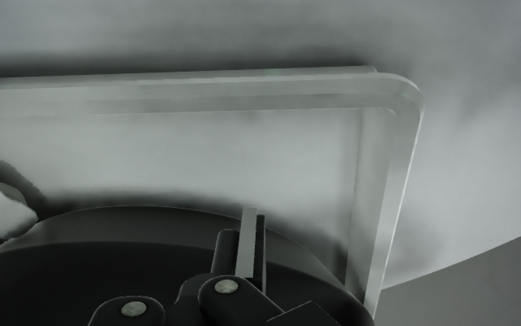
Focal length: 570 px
Question: What forward distance along the tool axis separates the fingertips from the spot at (178, 11), in inches?
Answer: Roughly 1.3in.

Question: Left of the end effector or right of it, where's the spot at (178, 11)?
Answer: Pretty sure it's left.

Question: Measure the gap from the fingertips to the spot at (359, 194). Measure in inches.
Answer: 3.1in away.

Question: Left or right: which way must the jaws travel to line up with the spot at (69, 153)?
Answer: left

Question: How far forward must the end effector still travel before its fingertips come level with the spot at (69, 153), in inches?
Answer: It's 2.9in.

Question: In this wrist-cam shot, should you move up or down to point straight at the spot at (178, 11)?
Answer: Shift up, then it points at the spot at (178, 11).

